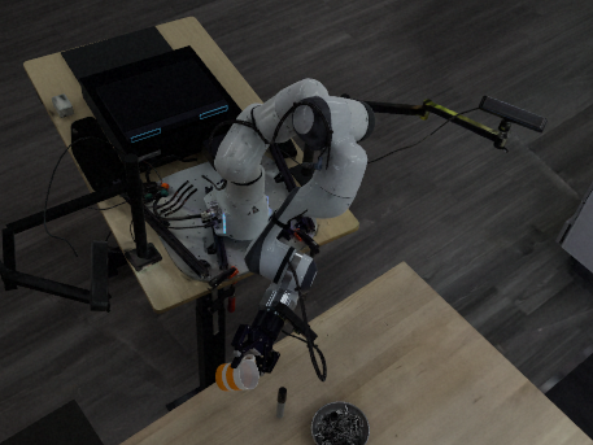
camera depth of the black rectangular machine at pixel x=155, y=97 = 249 centimeters
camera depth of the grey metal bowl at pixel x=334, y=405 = 193 centimeters
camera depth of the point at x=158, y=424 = 189 centimeters
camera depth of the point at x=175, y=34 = 291 centimeters
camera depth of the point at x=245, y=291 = 320 centimeters
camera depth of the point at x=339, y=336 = 209 centimeters
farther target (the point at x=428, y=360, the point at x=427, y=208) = the point at x=427, y=208
